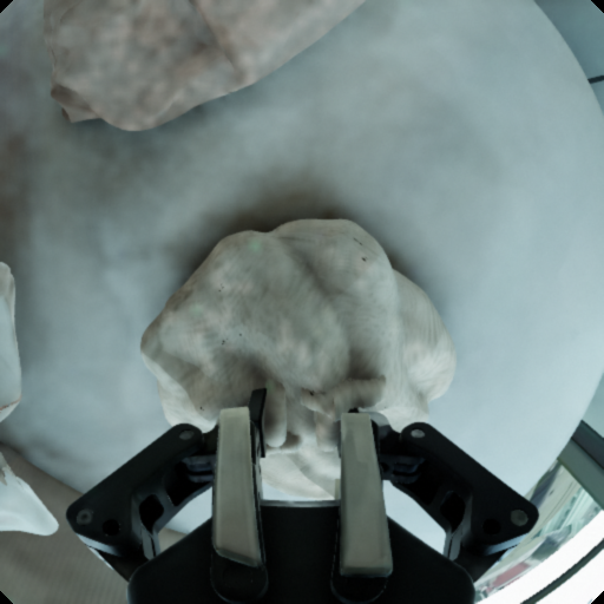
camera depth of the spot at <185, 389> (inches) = 4.7
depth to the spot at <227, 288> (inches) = 4.4
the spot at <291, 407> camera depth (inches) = 4.6
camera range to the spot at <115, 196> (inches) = 5.0
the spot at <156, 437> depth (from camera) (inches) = 6.9
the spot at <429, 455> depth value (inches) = 3.1
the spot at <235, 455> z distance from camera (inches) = 2.8
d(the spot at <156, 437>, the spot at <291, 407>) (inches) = 5.0
